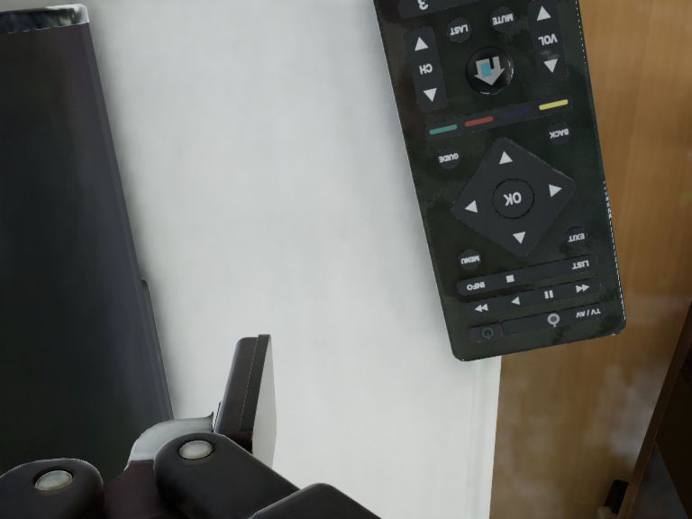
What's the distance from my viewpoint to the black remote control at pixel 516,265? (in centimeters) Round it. 25
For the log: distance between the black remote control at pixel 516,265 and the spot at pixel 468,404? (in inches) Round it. 3
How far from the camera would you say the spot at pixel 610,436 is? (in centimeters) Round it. 100
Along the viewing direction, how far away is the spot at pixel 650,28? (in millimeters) 848
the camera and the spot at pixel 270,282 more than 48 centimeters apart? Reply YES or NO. NO
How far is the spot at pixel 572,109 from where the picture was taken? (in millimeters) 234
